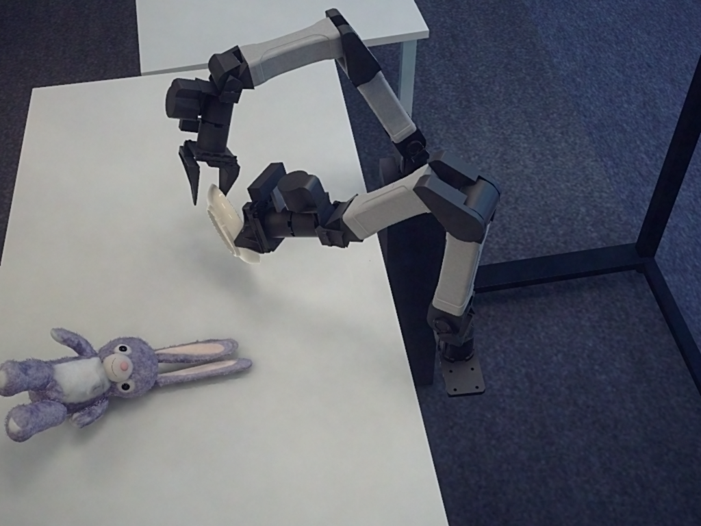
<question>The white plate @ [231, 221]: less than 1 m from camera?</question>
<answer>No.</answer>
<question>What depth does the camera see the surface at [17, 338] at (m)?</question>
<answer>1.59</answer>
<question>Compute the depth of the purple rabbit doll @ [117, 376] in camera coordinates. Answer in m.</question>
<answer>1.41</answer>
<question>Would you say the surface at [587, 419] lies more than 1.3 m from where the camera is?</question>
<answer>Yes.</answer>
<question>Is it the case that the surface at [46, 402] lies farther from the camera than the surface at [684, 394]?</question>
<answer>No.</answer>
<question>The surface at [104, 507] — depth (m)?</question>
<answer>1.35</answer>
